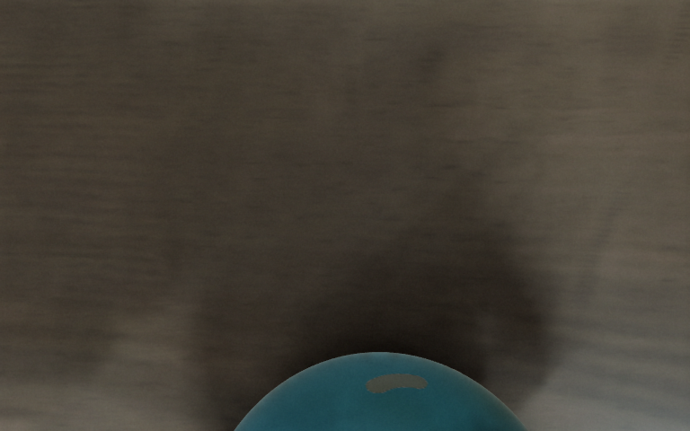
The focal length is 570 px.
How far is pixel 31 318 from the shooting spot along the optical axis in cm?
12.4

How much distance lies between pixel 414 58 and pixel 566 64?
33 millimetres

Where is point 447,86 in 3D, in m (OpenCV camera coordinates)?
(0.023, -0.028, 0.125)

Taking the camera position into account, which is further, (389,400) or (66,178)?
(66,178)

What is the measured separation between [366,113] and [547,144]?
4.0 cm

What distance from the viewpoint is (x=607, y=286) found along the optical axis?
4.77 inches

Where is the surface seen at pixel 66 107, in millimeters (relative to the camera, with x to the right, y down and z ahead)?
(-62, -24, 127)

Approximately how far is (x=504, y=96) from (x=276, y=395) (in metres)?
0.079

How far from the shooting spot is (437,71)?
0.411ft

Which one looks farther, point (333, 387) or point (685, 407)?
point (685, 407)

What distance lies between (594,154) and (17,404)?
136 millimetres

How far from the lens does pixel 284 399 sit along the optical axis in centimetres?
8.6

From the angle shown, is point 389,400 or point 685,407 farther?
point 685,407

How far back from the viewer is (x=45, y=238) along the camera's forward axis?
0.125m

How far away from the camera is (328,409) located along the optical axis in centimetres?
7.9

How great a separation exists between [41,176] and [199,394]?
59 mm

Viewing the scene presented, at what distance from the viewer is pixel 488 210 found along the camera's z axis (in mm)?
123

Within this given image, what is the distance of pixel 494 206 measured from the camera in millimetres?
123

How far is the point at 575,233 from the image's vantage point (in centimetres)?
12.2

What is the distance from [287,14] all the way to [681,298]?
105 mm

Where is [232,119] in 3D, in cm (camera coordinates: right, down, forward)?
(-2.5, -2.1, 12.6)
